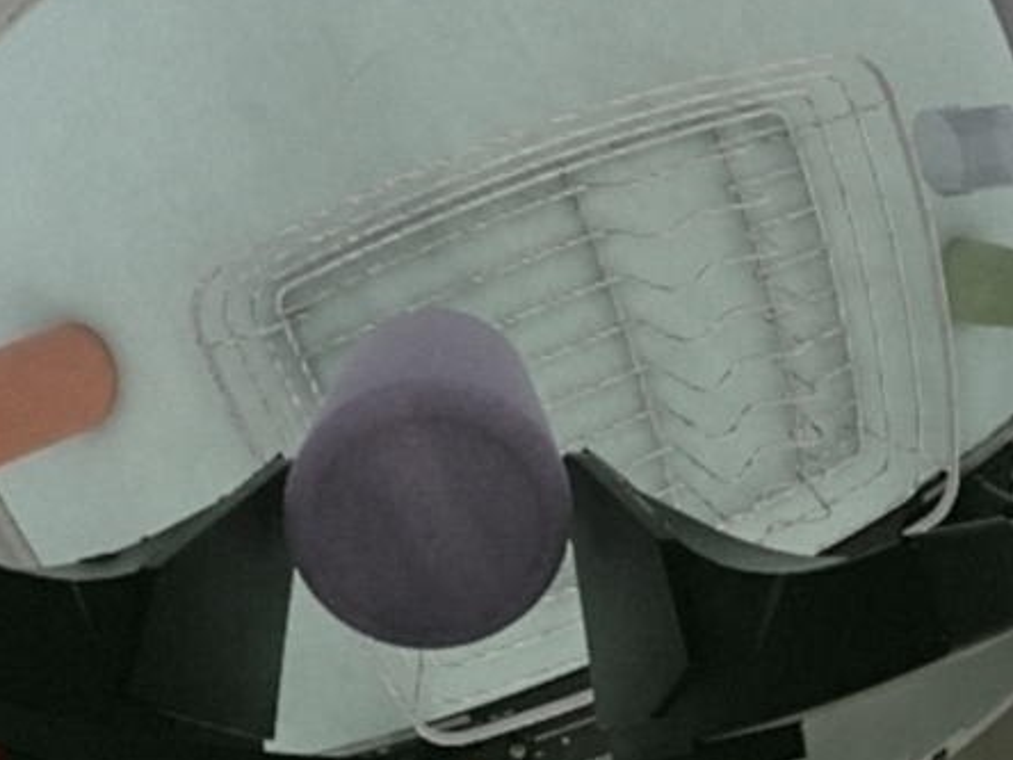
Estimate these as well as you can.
| estimated width of the purple cup at (434, 539) | 58 mm |
| less depth (the purple cup at (434, 539) vs the orange cup at (3, 400)) | the purple cup |
| straight-line distance the orange cup at (3, 400) to the clear cup at (984, 144) | 681 mm |
